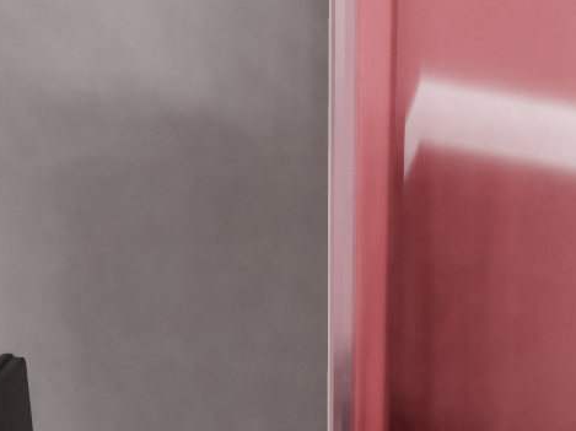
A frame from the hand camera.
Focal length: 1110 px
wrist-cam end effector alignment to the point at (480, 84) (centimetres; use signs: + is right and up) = 2.3, 2.9
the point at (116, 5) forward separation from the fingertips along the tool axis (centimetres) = 8.3
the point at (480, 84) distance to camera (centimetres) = 20.2
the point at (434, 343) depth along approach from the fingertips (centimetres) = 7.9
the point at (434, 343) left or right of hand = right
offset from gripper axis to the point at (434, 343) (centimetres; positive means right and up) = 1.6, -2.1
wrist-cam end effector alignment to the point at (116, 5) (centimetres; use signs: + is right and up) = -4.2, 4.2
